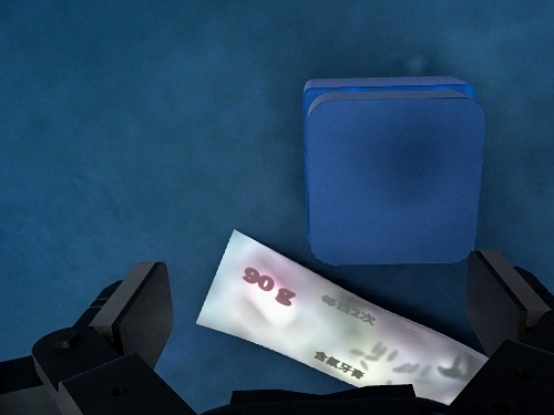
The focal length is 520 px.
Depth comparison between the blue block @ 402,208 and the point at 238,128: which is farther? Return JSON.
=> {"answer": "point at 238,128"}
which one closer to camera, the point at 94,305 or the white toothpaste tube @ 291,318? Return JSON.
=> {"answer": "point at 94,305"}
what is distance of the point at 387,62 to the camera
Report lengths in centimetres. Return JSON.
=> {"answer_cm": 21.3}
in the picture how much farther away the point at 83,58 is than the point at 464,200
Report lengths in centimetres. Return JSON.
=> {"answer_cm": 4.7}
Which is the far one, the point at 324,103 or the point at 290,381? Return JSON.
=> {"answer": "point at 290,381"}
